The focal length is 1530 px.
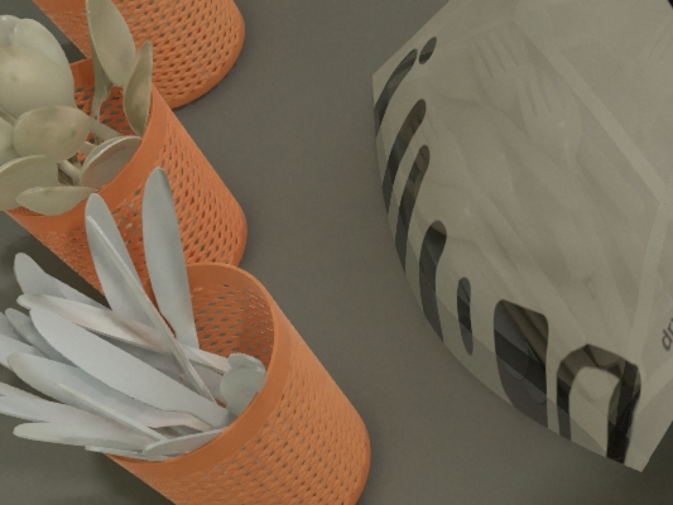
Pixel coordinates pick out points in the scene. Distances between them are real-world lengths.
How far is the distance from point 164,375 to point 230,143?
8.95 inches

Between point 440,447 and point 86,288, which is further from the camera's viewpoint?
point 86,288

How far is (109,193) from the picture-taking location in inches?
27.08

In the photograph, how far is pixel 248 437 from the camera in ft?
1.94

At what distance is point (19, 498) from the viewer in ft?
2.47

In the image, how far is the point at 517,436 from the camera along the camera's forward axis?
655 mm

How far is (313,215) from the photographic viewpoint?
0.77 m

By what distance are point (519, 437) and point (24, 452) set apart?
0.26 m

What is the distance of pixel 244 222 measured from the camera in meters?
0.78

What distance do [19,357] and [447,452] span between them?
19.0 cm

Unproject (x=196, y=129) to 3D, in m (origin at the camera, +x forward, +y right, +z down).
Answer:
(0.841, -0.077, -0.068)

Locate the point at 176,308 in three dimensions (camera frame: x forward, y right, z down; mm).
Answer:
(646, -68, 24)

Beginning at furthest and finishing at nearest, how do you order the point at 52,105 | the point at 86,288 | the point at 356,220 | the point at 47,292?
the point at 86,288, the point at 356,220, the point at 52,105, the point at 47,292

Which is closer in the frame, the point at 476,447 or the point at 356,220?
the point at 476,447

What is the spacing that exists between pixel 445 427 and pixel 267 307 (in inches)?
3.86

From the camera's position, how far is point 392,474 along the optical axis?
26.40 inches

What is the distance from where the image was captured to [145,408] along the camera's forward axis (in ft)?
2.05
